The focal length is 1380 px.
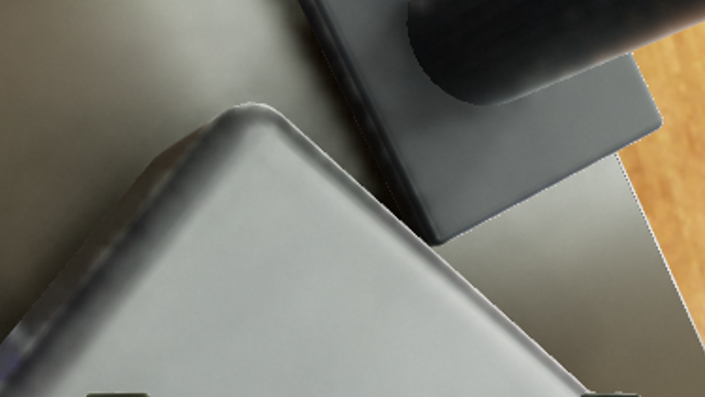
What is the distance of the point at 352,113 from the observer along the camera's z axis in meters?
0.28

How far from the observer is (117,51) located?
272 mm

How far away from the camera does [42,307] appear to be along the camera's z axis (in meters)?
0.23

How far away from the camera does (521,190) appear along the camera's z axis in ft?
0.91

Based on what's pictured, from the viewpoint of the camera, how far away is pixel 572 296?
0.30m

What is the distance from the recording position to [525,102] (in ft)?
0.92

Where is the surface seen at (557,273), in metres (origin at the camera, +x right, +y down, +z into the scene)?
(0.044, 0.016, 0.296)

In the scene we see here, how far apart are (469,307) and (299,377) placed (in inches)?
1.31

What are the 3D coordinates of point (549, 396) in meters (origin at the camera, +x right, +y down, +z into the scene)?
(0.034, 0.034, 0.235)

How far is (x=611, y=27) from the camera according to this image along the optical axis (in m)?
0.21

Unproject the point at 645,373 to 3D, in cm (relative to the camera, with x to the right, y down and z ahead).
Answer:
(6.4, 3.8, 30.0)

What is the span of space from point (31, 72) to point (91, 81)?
0.01 meters

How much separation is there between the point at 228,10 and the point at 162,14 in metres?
0.01

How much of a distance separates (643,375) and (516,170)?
0.06 metres

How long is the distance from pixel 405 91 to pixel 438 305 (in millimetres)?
59

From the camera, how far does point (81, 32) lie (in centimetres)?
27.0

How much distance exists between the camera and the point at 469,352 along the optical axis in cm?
23.0
